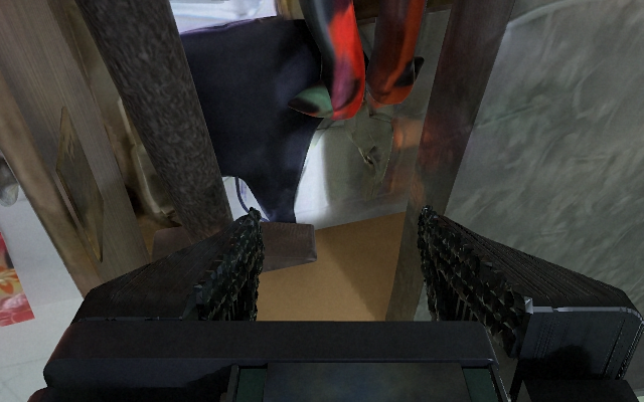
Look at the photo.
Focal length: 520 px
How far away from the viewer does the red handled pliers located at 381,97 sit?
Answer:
0.270 meters
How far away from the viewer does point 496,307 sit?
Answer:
0.101 meters
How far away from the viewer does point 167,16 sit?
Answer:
0.178 meters
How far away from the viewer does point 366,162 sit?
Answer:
0.318 meters
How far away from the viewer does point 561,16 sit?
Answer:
0.152 meters
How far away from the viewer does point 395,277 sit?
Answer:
0.287 meters
